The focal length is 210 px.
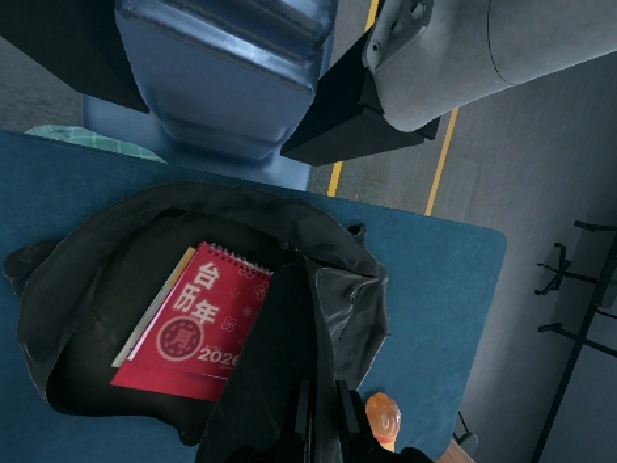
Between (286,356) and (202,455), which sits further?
(202,455)

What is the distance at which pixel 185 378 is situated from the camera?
0.827ft

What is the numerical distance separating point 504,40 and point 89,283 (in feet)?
1.489

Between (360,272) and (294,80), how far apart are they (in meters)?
0.307

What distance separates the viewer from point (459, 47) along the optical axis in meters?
0.231

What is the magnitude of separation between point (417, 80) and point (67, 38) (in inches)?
18.55

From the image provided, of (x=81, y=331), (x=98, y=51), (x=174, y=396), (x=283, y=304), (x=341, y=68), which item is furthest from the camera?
(x=341, y=68)

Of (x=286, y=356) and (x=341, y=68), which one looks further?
(x=341, y=68)

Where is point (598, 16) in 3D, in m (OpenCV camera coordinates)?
(0.211, -0.156, 0.160)

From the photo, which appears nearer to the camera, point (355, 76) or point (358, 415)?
point (358, 415)

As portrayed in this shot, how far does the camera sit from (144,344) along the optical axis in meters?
0.224

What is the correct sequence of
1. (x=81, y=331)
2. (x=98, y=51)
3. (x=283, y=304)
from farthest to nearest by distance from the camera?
1. (x=98, y=51)
2. (x=81, y=331)
3. (x=283, y=304)

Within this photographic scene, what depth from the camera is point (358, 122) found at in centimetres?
36.3

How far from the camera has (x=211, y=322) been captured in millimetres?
255

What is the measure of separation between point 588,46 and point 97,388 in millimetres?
570

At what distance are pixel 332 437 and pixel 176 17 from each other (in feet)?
1.384

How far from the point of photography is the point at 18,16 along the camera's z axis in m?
0.273

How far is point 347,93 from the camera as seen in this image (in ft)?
1.243

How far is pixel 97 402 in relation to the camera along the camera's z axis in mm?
231

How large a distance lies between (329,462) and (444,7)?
1.348 ft

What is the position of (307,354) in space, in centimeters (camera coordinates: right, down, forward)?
(-0.1, 8.9, 15.3)

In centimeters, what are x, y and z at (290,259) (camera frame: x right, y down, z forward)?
(-2.7, 4.1, 31.5)

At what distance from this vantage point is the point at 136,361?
222 millimetres
